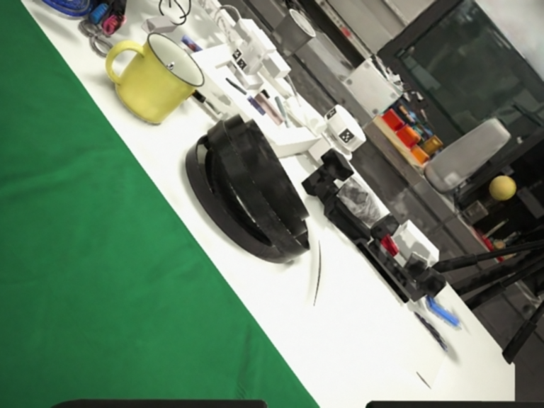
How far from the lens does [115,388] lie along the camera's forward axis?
41.7 centimetres

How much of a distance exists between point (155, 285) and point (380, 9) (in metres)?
1.636

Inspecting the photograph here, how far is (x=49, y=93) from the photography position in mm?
594

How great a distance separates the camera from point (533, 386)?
1756 mm

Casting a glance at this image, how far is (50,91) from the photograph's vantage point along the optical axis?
598 mm

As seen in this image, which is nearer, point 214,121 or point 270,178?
point 270,178

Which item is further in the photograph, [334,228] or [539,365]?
[539,365]

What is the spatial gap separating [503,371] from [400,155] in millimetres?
611

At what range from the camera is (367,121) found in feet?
5.412

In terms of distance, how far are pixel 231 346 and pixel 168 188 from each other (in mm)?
237

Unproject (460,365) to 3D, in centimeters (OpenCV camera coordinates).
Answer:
(36.4, 31.2, 106.2)

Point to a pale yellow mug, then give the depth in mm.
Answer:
(157, 91), 725 mm

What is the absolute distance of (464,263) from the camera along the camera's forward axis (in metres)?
1.309

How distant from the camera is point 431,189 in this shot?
5.433 feet

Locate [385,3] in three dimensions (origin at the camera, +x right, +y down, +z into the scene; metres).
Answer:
(0.389, -0.685, 1.885)

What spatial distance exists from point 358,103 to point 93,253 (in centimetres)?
127.3

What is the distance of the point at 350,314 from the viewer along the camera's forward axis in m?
0.846

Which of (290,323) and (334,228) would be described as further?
(334,228)
